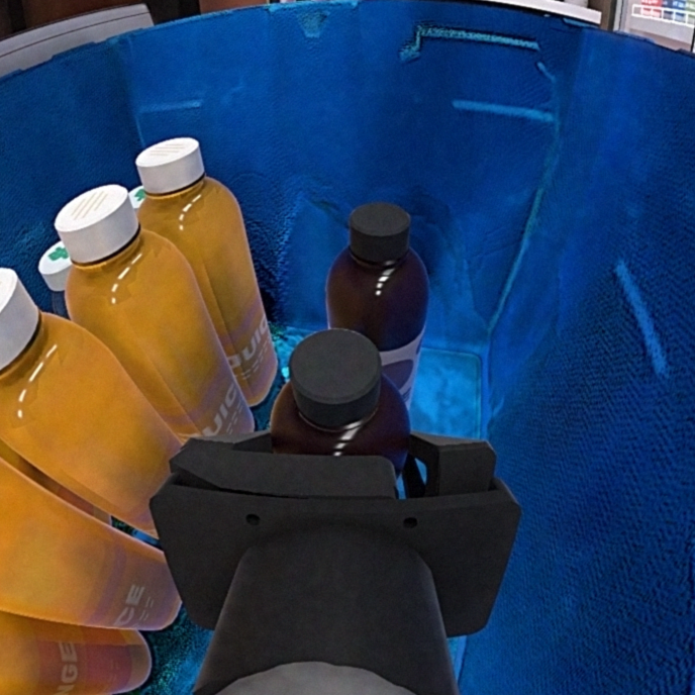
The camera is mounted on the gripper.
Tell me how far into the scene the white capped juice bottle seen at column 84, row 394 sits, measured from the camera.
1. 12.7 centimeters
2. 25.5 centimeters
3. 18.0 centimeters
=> 1
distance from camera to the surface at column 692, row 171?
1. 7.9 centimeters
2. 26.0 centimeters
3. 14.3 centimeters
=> 1
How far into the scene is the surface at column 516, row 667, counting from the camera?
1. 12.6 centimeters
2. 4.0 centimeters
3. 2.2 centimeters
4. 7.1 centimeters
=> 1
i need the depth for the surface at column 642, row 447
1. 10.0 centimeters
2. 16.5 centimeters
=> 1
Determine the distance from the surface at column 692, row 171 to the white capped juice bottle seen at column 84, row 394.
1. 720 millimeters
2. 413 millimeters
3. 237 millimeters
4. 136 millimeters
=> 3
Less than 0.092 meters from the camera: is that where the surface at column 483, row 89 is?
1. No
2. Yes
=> 1
